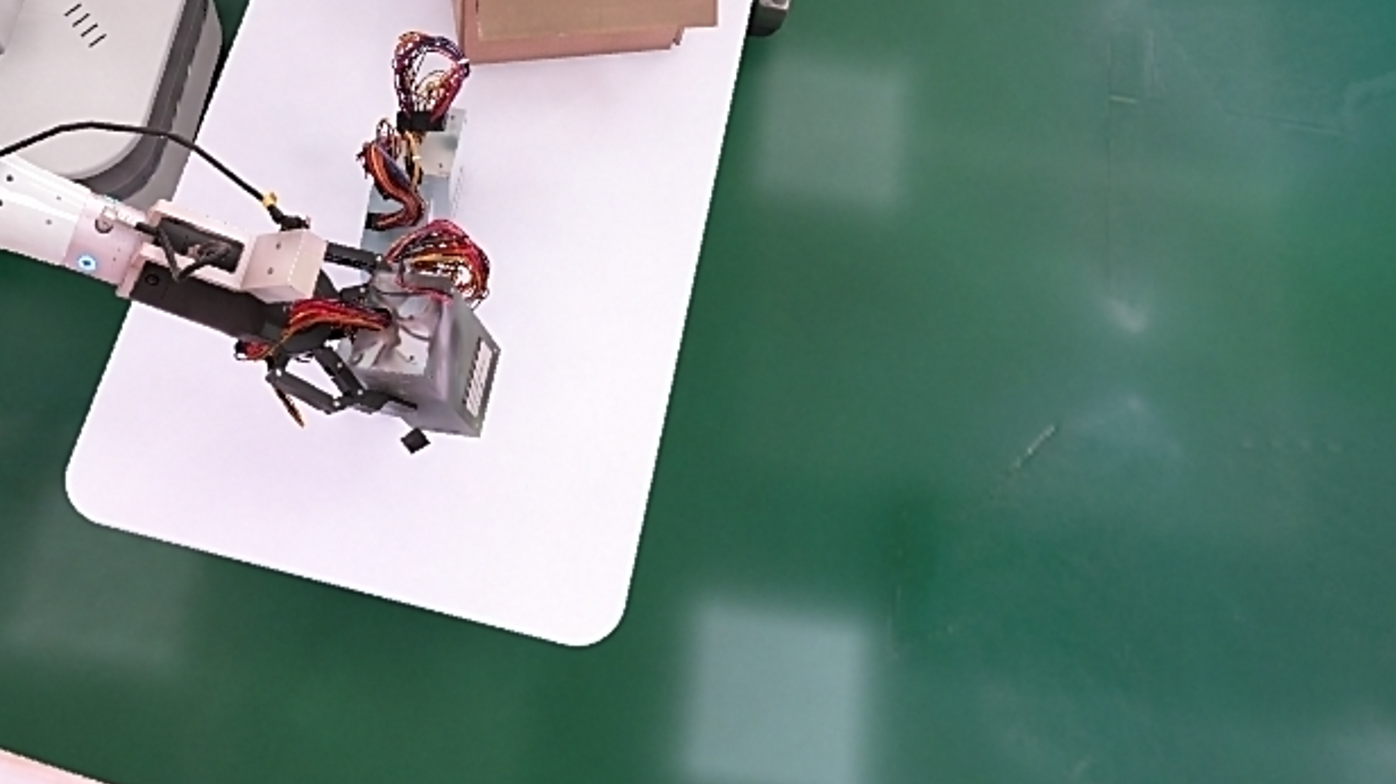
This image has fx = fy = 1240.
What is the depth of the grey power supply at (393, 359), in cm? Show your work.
Actual span ≈ 14.6 cm
Edge pixels: (372, 276), (418, 450)
Span in the image = √((418 - 372)² + (450 - 276)²) = 180 px
Distance = focal length · actual span / span in the image = 1240 · 14.6 / 180 = 100.6 cm
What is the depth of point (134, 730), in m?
1.72
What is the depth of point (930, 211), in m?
2.09
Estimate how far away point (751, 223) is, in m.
2.06
